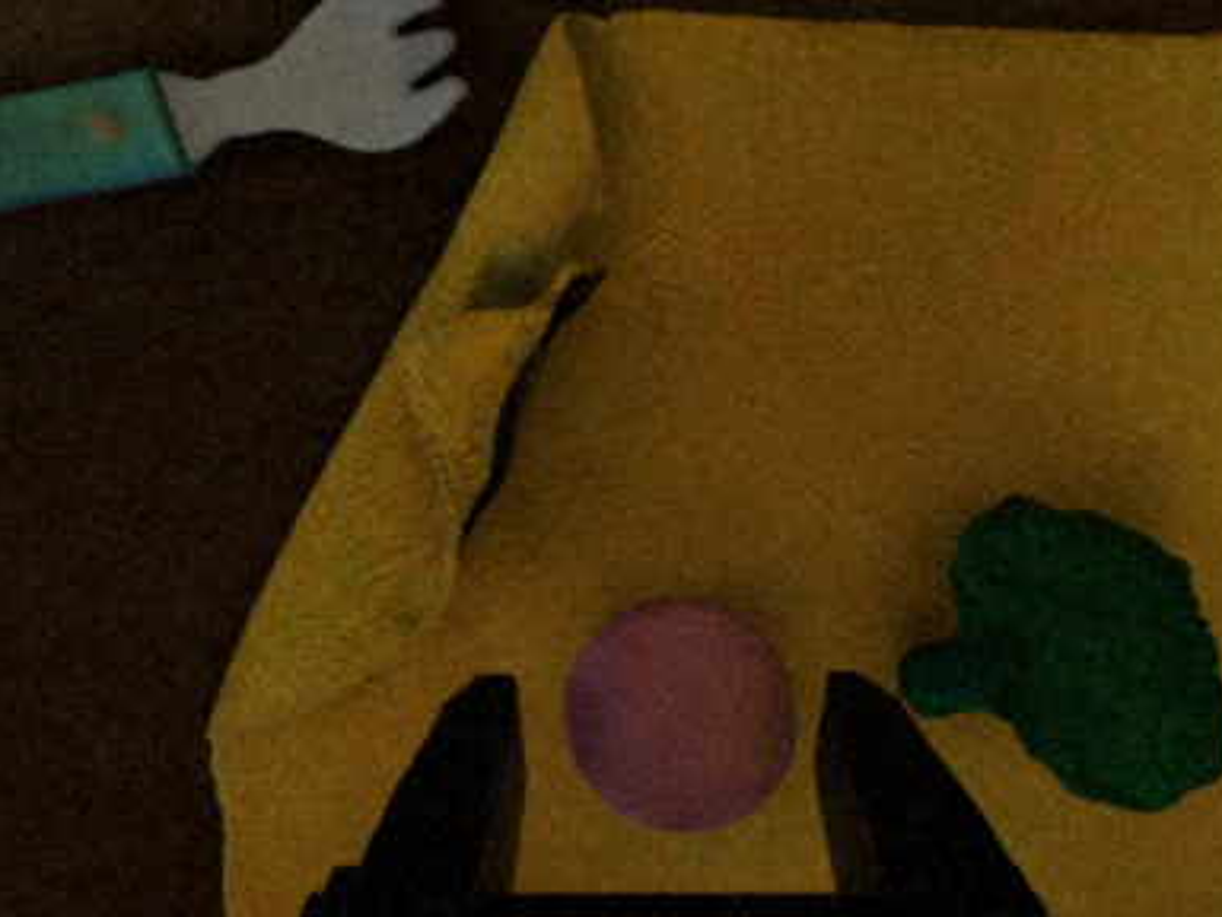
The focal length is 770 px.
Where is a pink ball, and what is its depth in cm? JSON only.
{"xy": [634, 705], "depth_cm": 12.7}
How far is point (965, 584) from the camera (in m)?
0.122
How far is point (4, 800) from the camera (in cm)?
18.5
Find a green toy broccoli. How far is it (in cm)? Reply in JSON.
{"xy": [1131, 679], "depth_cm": 10.9}
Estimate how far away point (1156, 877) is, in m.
0.187
